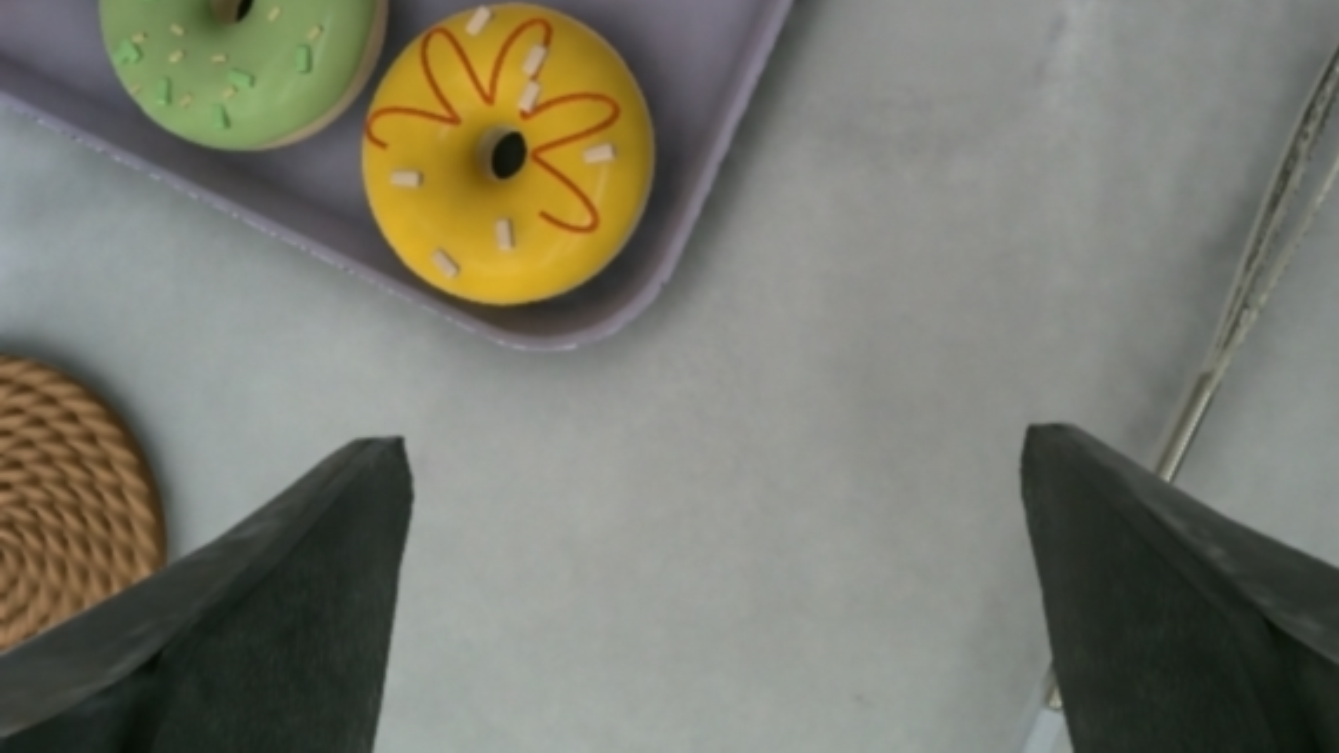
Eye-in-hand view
- Looking at the yellow donut at pixel (554, 57), how wide is it (cm)?
= 6.5
